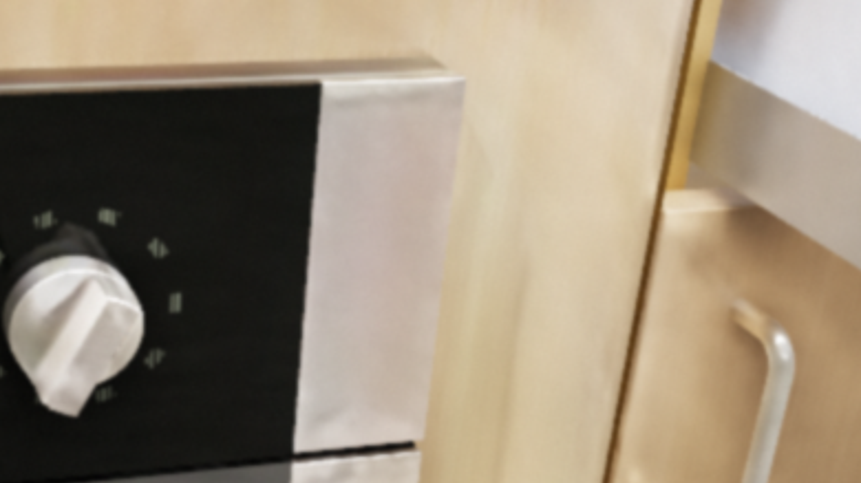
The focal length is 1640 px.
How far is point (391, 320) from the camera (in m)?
0.50
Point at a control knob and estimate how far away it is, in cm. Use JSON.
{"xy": [102, 325], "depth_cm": 43.7}
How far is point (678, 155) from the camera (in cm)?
55.3
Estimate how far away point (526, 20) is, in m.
0.49
